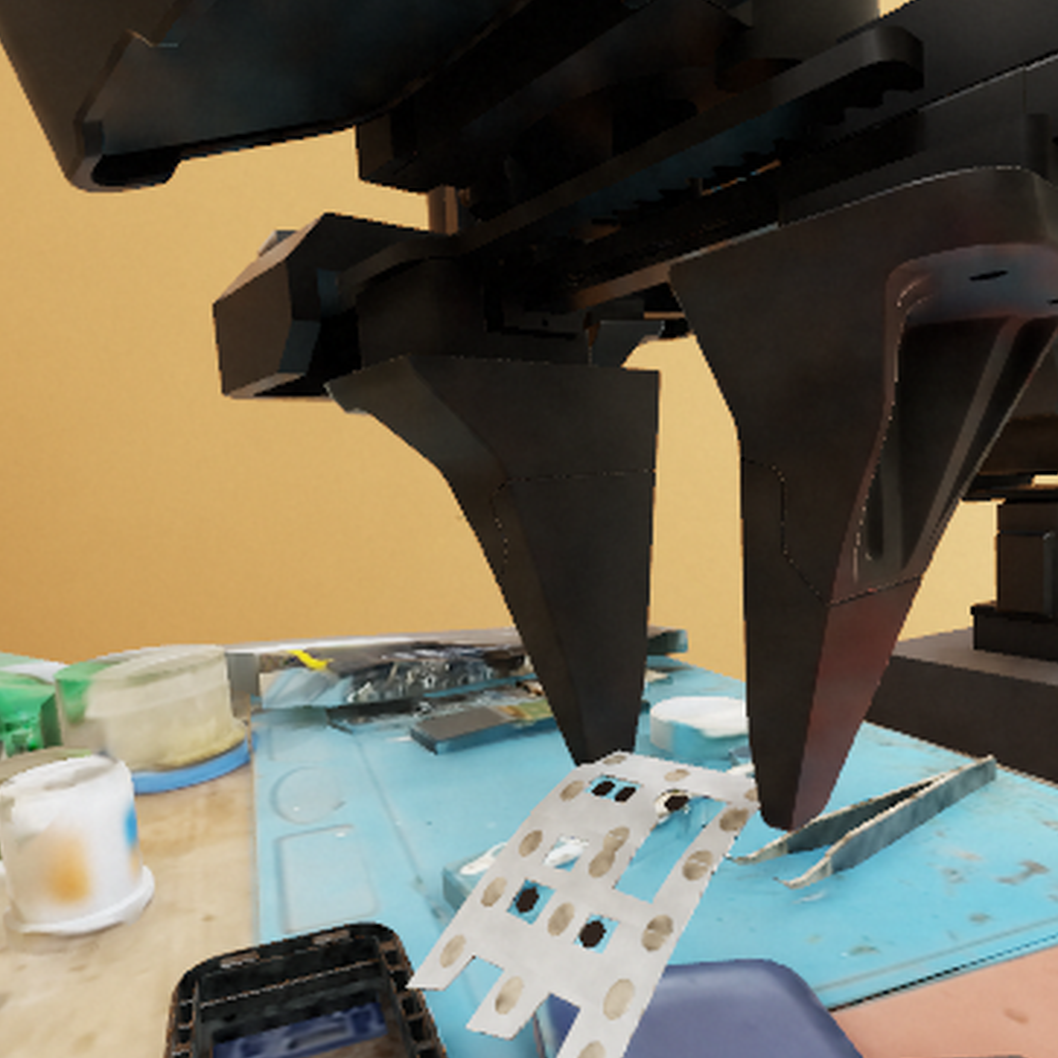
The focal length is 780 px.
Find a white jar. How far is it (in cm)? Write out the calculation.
Location: (51, 846)
Edges: (48, 764), (87, 946)
Size in pixels = sqrt((87 - 48)^2 + (946 - 764)^2) = 186 px
Actual size ≈ 5.0 cm
Depth = focal length * actual size / size in pixels = 780 * 5.0 / 186 = 21.0 cm
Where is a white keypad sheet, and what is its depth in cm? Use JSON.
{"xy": [645, 931], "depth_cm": 9.3}
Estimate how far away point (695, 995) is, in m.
0.143
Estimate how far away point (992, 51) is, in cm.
7.5
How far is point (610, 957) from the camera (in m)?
0.093
